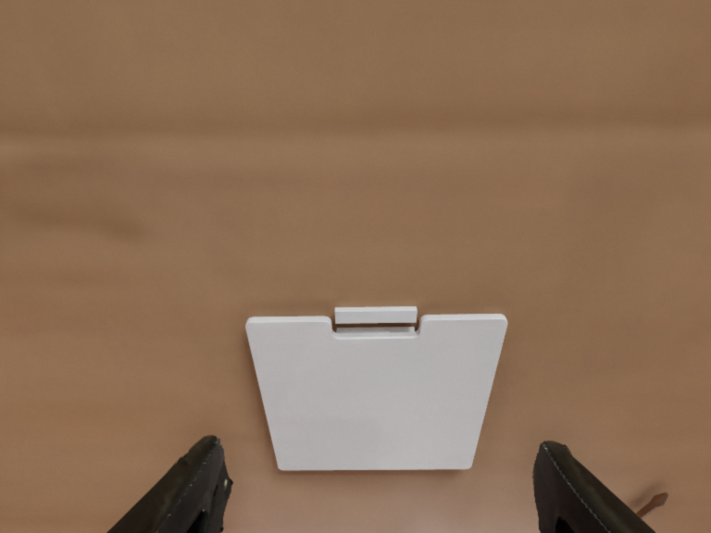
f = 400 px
**Question:** Before grasping the point at (302, 10), what lateral and vertical alignment move is needed?
(A) 1.3cm to the left; 8.9cm down
(B) 1.3cm to the left; 8.9cm up
**Answer:** B

**Question:** For a straight-on approach to the point at (375, 203), what lateral and vertical repositioning does the gripper need first?
(A) 0.2cm to the left; 5.9cm down
(B) 0.2cm to the left; 5.9cm up
**Answer:** B

**Question:** Is the gripper more to the left than the point at (239, 428) is?
(A) Yes
(B) No
**Answer:** B

